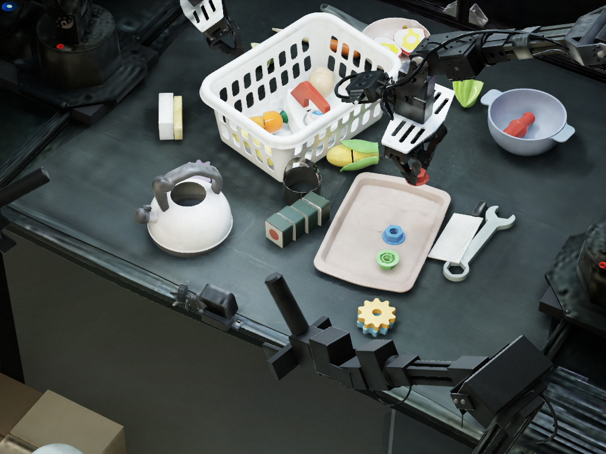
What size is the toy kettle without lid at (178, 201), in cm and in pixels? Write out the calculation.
Actual span ≈ 13.3 cm
Edge pixels: (170, 170), (194, 257)
Span in pixels = √((194 - 170)² + (257 - 170)²) = 90 px
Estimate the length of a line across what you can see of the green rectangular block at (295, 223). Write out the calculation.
Actual span ≈ 4.9 cm
Edge pixels: (285, 206), (302, 235)
Span in pixels = √((302 - 285)² + (235 - 206)²) = 34 px
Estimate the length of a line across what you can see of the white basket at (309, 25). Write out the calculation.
Actual span ≈ 28.6 cm
Edge pixels: (223, 142), (381, 45)
Span in pixels = √((381 - 223)² + (142 - 45)²) = 185 px
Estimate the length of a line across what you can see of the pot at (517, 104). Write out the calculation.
Actual span ≈ 12.3 cm
Edge pixels: (490, 133), (560, 101)
Span in pixels = √((560 - 490)² + (133 - 101)²) = 77 px
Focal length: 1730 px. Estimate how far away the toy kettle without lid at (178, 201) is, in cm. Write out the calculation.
Distance from the camera = focal length · actual span / span in pixels = 1730 · 13.3 / 90 = 255.7 cm
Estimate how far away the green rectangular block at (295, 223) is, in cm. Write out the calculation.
Distance from the camera = focal length · actual span / span in pixels = 1730 · 4.9 / 34 = 249.3 cm
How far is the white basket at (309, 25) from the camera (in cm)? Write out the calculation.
Distance from the camera = focal length · actual span / span in pixels = 1730 · 28.6 / 185 = 267.4 cm
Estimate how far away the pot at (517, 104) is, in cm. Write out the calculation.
Distance from the camera = focal length · actual span / span in pixels = 1730 · 12.3 / 77 = 276.4 cm
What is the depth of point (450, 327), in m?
2.413
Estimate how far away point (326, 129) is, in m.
2.593
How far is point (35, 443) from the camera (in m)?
2.895
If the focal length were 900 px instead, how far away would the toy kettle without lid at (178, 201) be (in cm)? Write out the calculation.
Distance from the camera = focal length · actual span / span in pixels = 900 · 13.3 / 90 = 133.0 cm
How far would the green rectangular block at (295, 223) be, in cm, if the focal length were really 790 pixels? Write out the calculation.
Distance from the camera = focal length · actual span / span in pixels = 790 · 4.9 / 34 = 113.9 cm
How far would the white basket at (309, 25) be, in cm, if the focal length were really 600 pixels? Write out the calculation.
Distance from the camera = focal length · actual span / span in pixels = 600 · 28.6 / 185 = 92.8 cm
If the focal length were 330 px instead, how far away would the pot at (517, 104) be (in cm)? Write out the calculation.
Distance from the camera = focal length · actual span / span in pixels = 330 · 12.3 / 77 = 52.7 cm
